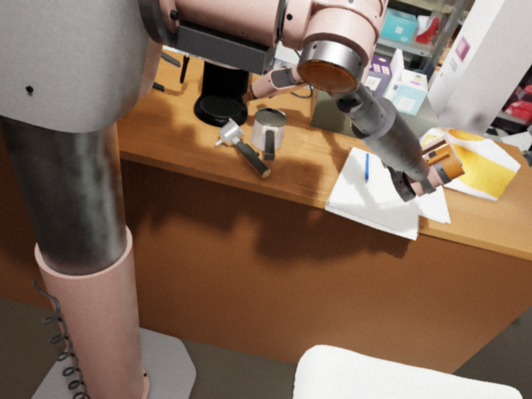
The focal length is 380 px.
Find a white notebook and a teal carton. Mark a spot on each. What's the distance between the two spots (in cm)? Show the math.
White notebook: at (355, 191), depth ≈ 99.4 cm
Teal carton: at (404, 31), depth ≈ 217.0 cm
Offset in the image plane ≈ 104.1 cm
Depth offset = 217.0 − 99.4 = 117.6 cm
Straight-line distance = √(offset in the image plane² + depth offset²) = √(104.1² + 117.6²) = 157.1 cm
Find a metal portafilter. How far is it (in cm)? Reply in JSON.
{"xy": [228, 131], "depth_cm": 99.0}
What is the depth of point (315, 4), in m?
0.40
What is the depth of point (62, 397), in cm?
125.2
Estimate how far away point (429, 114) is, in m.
1.19
